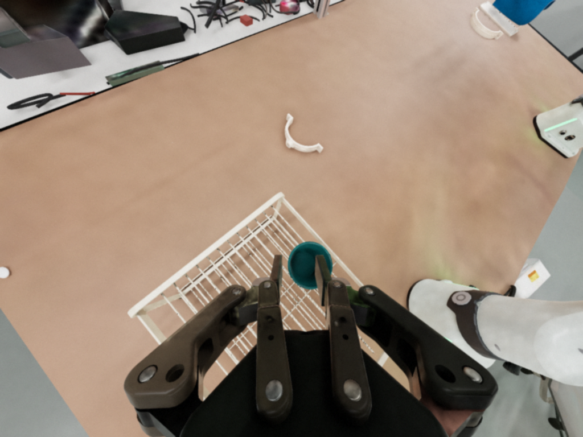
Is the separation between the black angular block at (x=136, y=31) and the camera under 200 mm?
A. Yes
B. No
B
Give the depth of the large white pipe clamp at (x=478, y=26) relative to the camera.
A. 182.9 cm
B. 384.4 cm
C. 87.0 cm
C
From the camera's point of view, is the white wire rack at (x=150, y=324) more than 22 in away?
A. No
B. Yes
A
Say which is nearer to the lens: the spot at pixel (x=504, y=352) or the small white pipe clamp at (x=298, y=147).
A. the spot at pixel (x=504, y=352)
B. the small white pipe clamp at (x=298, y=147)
A
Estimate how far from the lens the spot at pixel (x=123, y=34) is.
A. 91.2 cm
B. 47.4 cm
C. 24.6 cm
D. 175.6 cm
B
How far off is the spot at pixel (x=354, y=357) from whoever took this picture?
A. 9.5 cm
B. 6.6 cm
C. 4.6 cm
B
